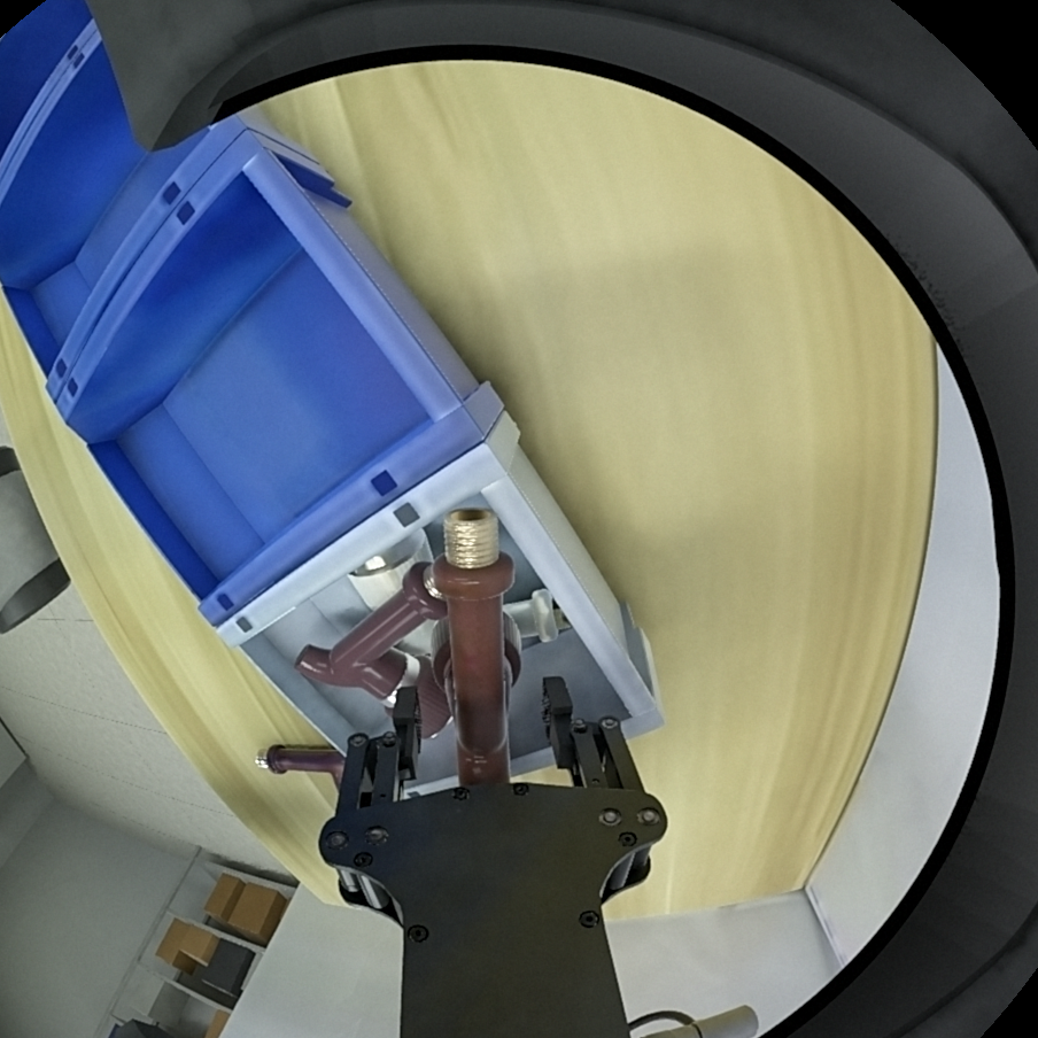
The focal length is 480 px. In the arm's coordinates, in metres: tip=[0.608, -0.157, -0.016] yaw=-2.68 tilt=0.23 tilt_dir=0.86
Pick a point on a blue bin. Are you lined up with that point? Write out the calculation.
Blue bin: pixel (247, 350)
Where the gripper would land: (488, 677)
Error right in the picture ≈ -0.119 m
Error up in the picture ≈ 0.129 m
Picture right, in the arm's axes = (cos(yaw), sin(yaw)) = (cos(-2.68), sin(-2.68)) = (-0.895, -0.445)
Picture up, in the arm's axes = (-sin(yaw), cos(yaw)) = (0.445, -0.895)
Move = error right · picture right + error up · picture up = -0.119 · (-0.895, -0.445) + 0.129 · (0.445, -0.895) = (0.164, -0.062) m
New position = tip + move = (0.608, -0.157) + (0.164, -0.062) = (0.772, -0.219) m
Length of the move = √(0.164² + (-0.062)²) = 0.175 m
Lined up (within 0.02 m)? 0.175 ≥ 0.02, so no
